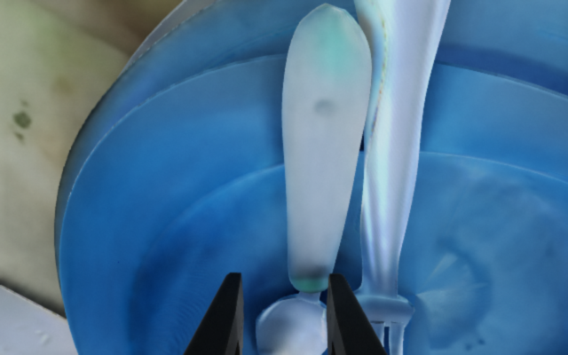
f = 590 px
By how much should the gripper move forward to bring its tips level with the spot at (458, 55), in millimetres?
32 mm

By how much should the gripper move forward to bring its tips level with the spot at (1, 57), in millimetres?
86 mm

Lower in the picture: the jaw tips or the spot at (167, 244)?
the jaw tips

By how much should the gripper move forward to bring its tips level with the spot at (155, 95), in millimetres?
13 mm

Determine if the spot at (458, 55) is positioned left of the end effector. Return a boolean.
false

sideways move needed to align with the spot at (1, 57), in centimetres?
left by 9.5 cm

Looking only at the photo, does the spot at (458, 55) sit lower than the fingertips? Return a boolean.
false

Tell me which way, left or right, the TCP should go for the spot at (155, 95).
left

